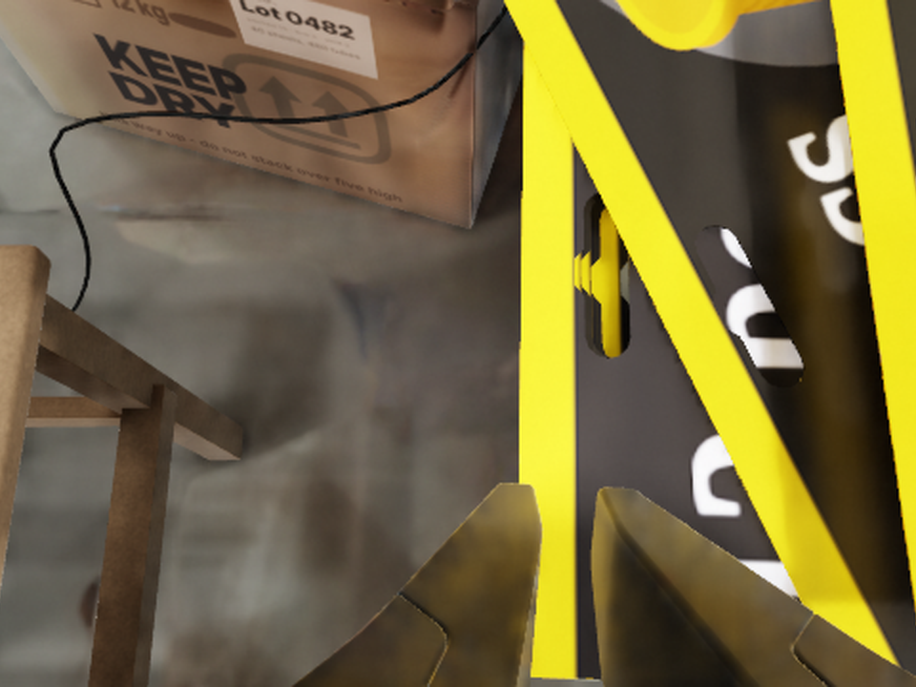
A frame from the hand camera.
The axial distance from the jaws to the spot at column 899, row 4 is 48 millimeters.
Laterally, the spot at column 899, row 4 lies away from the gripper tips by 51 millimeters right.
In the gripper's camera frame, the direction toward the spot at column 899, row 4 is up.
To face the spot at column 733, row 102 head-on, the hand should translate 30 millimeters right and 45 millimeters up.
Aligning the TCP with the spot at column 888, row 134 requires a shift to the right.
From the hand camera's perspective, the spot at column 888, row 134 is offset from the gripper centerline by 42 millimeters up.
